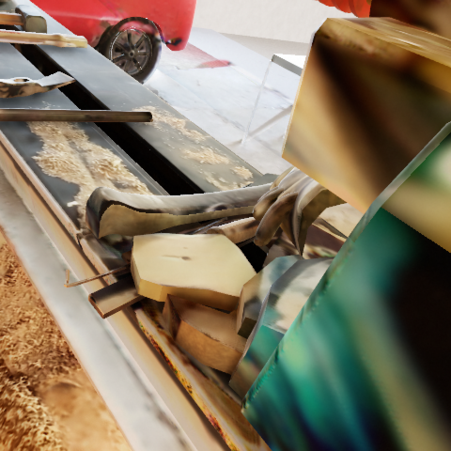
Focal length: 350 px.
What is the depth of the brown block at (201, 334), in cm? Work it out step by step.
Physical size ~ 4.6 cm
Edges: (195, 358), (209, 307)
Apparent size = sqrt((209 - 195)**2 + (358 - 307)**2) = 53 px
Distance from the camera = focal length * physical size / apparent size = 350 * 4.6 / 53 = 30.4 cm
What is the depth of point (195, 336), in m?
0.30
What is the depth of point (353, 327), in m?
0.18
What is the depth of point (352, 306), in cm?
17.5
